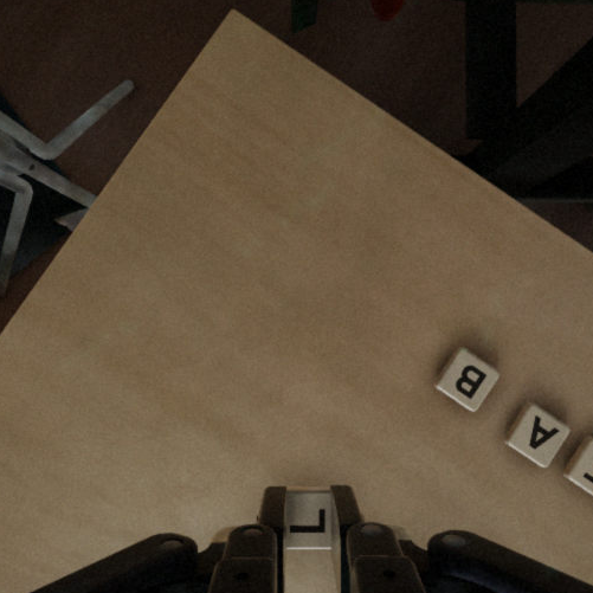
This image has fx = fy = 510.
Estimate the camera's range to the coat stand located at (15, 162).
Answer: 0.54 metres
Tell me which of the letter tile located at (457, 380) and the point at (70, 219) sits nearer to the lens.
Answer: the letter tile located at (457, 380)
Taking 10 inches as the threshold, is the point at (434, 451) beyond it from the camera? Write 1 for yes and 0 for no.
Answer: 0
